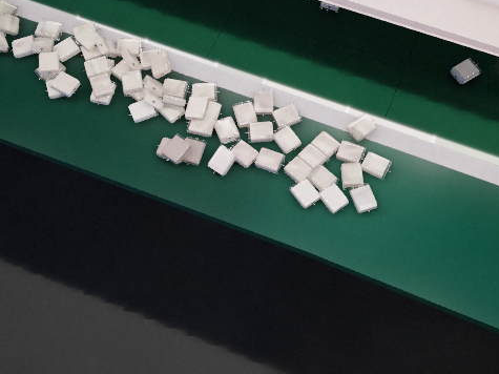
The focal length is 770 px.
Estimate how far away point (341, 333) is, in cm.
213.2
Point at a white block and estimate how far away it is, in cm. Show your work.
Pixel: (360, 123)
Opposite edges: (349, 135), (373, 119)
Apparent size = sqrt((373 - 349)^2 + (135 - 119)^2) = 29 px
Real size ≈ 5.9 cm
Depth = focal length * real size / apparent size = 770 * 5.9 / 29 = 156.7 cm
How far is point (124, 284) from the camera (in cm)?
218.3
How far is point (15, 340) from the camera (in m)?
2.098
